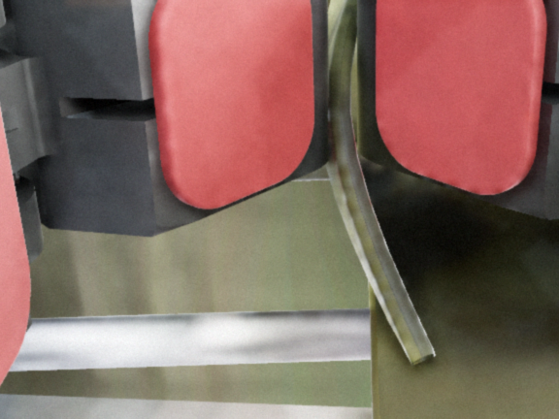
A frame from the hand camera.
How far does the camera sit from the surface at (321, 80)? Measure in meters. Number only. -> 0.138
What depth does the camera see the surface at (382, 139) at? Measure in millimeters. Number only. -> 138
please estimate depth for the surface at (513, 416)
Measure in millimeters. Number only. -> 114
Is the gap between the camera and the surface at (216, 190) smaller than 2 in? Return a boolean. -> False
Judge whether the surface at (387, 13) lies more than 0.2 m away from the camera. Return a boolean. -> False
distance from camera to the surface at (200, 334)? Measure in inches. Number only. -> 7.5
